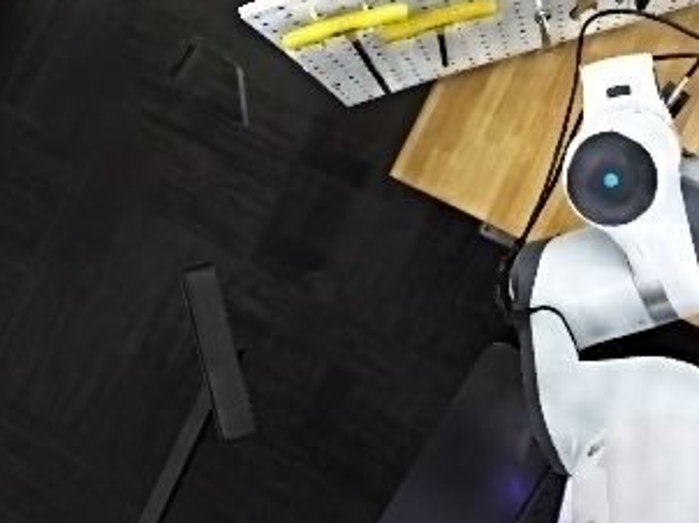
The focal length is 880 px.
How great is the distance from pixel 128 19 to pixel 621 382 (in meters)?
1.918

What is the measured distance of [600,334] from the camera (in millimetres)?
710

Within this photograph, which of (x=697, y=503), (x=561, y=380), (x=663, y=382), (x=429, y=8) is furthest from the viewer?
(x=429, y=8)

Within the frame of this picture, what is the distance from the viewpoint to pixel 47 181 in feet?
7.249

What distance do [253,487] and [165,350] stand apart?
372 mm

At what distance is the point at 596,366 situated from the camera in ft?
1.826

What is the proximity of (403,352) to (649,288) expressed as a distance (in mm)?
1316

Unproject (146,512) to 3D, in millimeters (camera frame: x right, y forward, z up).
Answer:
(-205, 955, -256)

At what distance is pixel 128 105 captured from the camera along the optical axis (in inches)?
85.15

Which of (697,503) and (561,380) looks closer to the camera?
(697,503)

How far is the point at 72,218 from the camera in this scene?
2.188 metres

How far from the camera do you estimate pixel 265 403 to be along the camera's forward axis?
2.048m

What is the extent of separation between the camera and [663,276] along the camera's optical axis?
66.1 centimetres

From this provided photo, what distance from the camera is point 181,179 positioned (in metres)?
2.120

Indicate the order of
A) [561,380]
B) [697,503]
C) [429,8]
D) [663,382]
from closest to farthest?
[697,503], [663,382], [561,380], [429,8]

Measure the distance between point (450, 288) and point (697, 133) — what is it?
887 millimetres

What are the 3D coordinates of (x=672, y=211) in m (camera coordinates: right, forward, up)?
(0.244, 0.643, 0.037)

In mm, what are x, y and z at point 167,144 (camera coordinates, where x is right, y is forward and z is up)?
(-429, 2133, 283)

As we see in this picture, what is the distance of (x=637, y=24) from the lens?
1149 mm

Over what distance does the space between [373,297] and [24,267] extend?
2.846ft

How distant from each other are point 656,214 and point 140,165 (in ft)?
5.556

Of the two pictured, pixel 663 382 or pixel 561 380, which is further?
pixel 561 380
